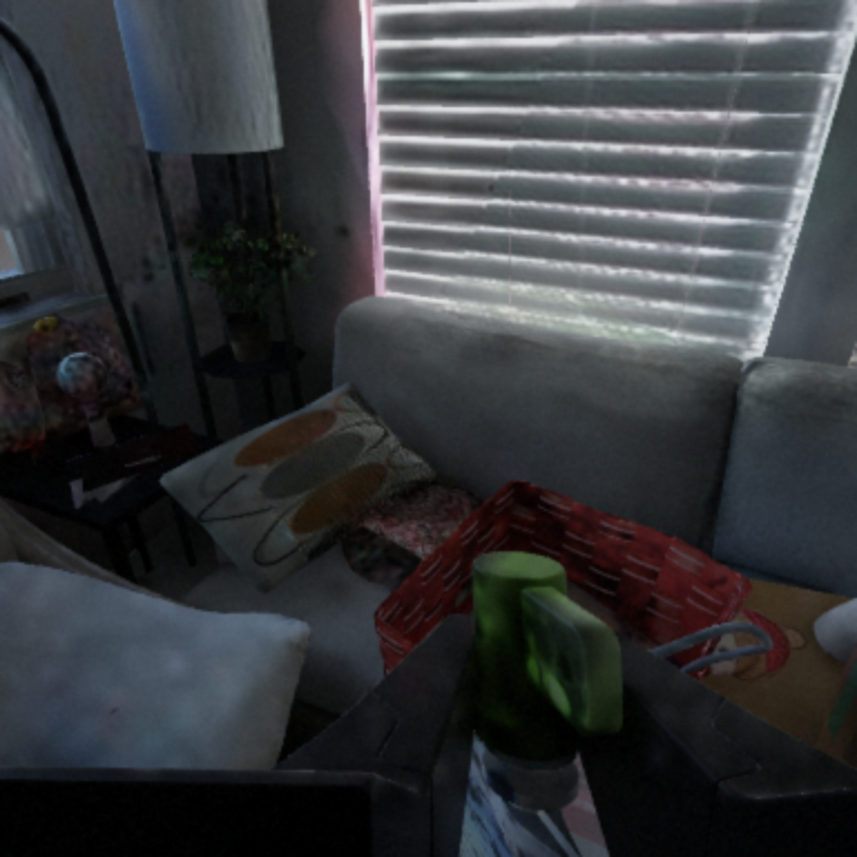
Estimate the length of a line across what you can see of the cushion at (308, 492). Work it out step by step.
Actual size ≈ 26.1 cm
Edge pixels: (263, 426), (340, 539)
Size in pixels = √((340 - 263)² + (539 - 426)²) = 137 px
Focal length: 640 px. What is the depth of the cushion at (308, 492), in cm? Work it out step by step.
Distance = focal length · actual size / size in pixels = 640 · 26.1 / 137 = 121.9 cm
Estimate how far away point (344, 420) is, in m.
1.31
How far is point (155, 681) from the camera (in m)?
0.85
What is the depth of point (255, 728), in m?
0.83
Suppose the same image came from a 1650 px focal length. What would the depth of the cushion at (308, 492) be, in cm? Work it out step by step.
Distance = focal length · actual size / size in pixels = 1650 · 26.1 / 137 = 314.3 cm
